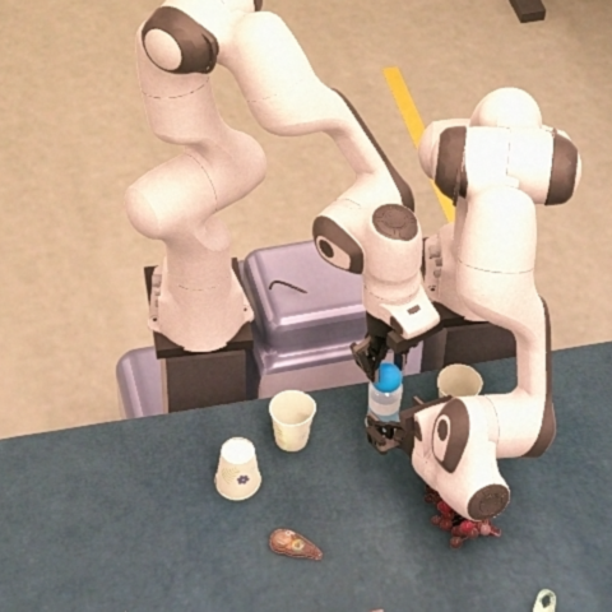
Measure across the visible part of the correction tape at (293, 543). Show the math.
Actual size ≈ 8.1 cm
Edges: (270, 538), (319, 550)
Size in pixels = √((319 - 270)² + (550 - 538)²) = 50 px
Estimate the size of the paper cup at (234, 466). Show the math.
Actual size ≈ 10.2 cm
Edges: (228, 440), (242, 499)
Size in pixels = √((242 - 228)² + (499 - 440)²) = 61 px
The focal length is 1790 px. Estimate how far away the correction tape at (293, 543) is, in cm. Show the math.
Distance = focal length · actual size / size in pixels = 1790 · 8.1 / 50 = 290.0 cm
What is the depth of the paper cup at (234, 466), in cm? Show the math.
Distance = focal length · actual size / size in pixels = 1790 · 10.2 / 61 = 299.3 cm
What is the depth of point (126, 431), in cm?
300.5
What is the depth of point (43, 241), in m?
4.37
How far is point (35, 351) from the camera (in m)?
4.13
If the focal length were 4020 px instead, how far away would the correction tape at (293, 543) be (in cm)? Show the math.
Distance = focal length · actual size / size in pixels = 4020 · 8.1 / 50 = 651.2 cm
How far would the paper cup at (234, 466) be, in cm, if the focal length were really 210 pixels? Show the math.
Distance = focal length · actual size / size in pixels = 210 · 10.2 / 61 = 35.1 cm
